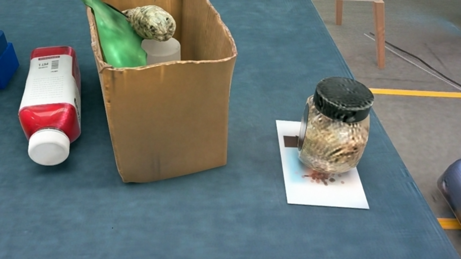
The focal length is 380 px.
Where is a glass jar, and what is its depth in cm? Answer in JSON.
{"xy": [332, 142], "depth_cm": 41.2}
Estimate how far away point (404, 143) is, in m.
1.660
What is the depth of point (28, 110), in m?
0.422
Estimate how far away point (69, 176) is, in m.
0.429
